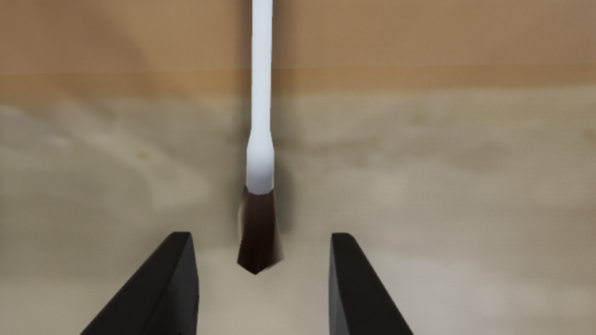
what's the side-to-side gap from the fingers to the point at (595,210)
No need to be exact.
Right by 6 centimetres
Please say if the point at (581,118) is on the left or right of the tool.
Right
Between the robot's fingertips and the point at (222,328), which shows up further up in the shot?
The robot's fingertips
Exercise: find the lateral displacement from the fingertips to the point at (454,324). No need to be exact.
Right by 4 centimetres
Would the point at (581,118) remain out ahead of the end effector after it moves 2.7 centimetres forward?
No
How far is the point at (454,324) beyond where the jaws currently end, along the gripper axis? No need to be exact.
1 centimetre
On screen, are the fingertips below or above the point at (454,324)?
Above
